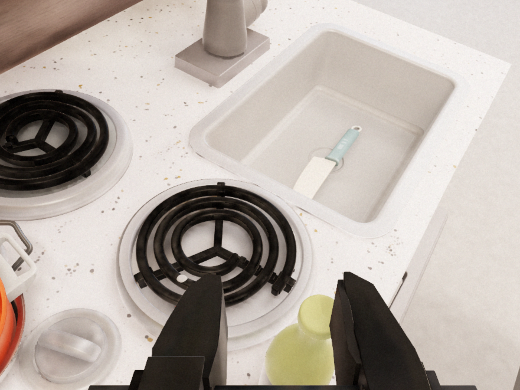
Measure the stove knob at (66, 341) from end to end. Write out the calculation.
True size ≈ 3.7 cm
Edge pixels: (54, 323), (88, 376)
Size in the image = √((88 − 54)² + (376 − 323)²) = 63 px
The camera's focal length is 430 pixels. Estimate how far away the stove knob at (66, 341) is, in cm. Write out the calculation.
Distance from the camera = focal length × true size / size in the image = 430 × 3.7 / 63 = 25.3 cm
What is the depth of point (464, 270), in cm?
106.7
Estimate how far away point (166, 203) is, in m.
0.292
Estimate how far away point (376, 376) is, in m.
0.103
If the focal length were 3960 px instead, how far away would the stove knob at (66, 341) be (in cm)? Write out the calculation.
Distance from the camera = focal length × true size / size in the image = 3960 × 3.7 / 63 = 232.6 cm
